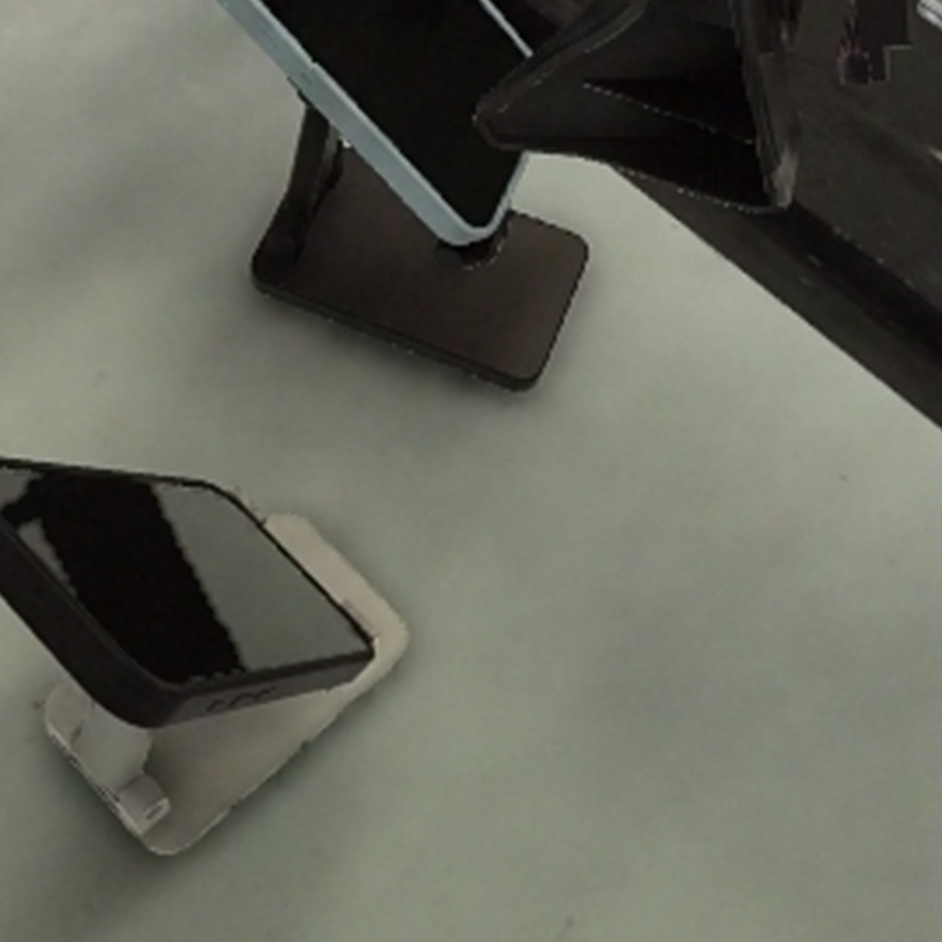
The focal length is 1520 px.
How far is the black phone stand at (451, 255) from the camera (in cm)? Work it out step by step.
True span ~ 11.3 cm
Edges: (287, 190), (570, 303)
Span in pixels = sqrt((570 - 287)**2 + (303 - 190)**2) = 305 px
Depth = focal length * true span / span in pixels = 1520 * 11.3 / 305 = 56.3 cm
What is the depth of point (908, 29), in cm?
33.3
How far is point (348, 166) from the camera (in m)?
0.581
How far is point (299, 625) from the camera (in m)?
0.412
